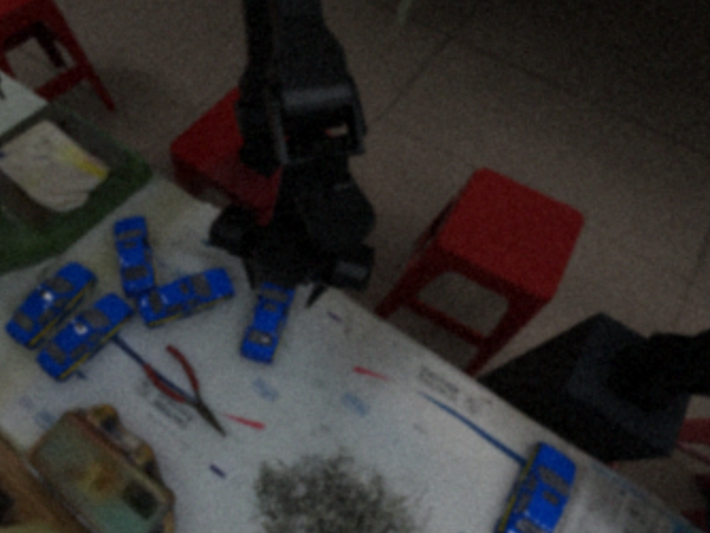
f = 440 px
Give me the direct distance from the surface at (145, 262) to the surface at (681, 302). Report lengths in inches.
67
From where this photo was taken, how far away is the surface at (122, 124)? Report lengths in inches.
63
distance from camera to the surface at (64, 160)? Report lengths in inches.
23
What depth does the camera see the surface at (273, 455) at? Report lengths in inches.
21
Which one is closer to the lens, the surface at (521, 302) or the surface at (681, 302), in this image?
surface at (521, 302)
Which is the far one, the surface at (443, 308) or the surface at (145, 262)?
surface at (443, 308)
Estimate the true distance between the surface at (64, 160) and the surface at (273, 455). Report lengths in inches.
20
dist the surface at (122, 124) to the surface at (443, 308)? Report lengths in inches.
54
